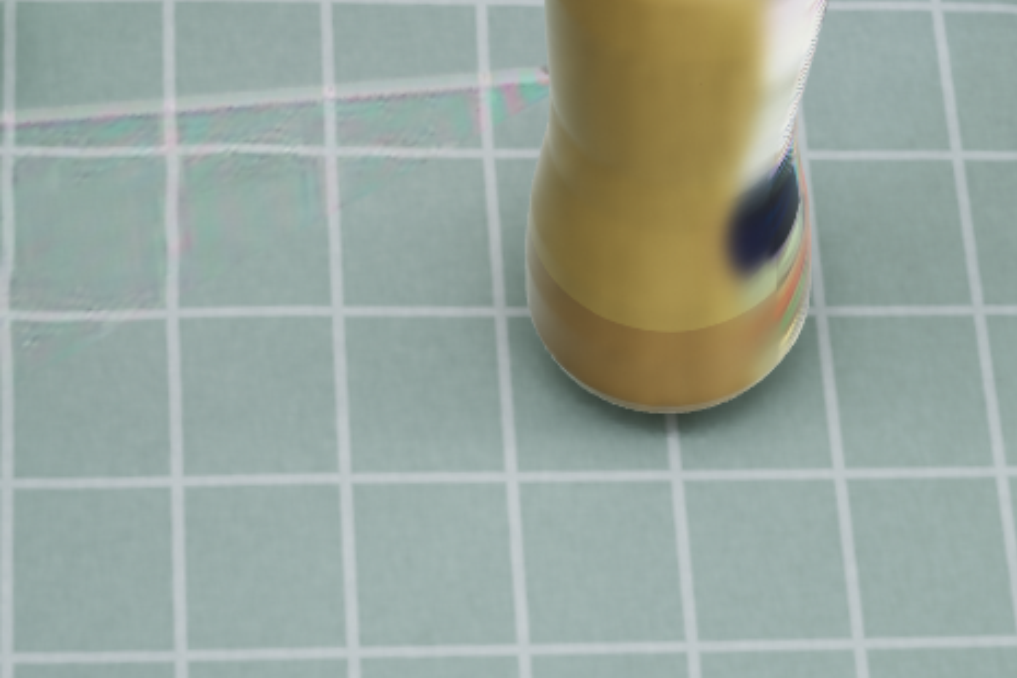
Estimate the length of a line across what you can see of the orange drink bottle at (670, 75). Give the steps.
Actual size ≈ 5.7 cm
Edges: (549, 65), (804, 87)
Size in pixels = √((804 - 549)² + (87 - 65)²) = 256 px
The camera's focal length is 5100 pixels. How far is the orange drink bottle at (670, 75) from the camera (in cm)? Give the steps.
Distance = focal length × actual size / size in pixels = 5100 × 5.7 / 256 = 113.6 cm
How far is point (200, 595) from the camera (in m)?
1.161
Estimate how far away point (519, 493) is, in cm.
119.0
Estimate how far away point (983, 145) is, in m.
1.271
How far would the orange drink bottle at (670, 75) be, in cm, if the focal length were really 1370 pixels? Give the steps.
Distance = focal length × actual size / size in pixels = 1370 × 5.7 / 256 = 30.5 cm
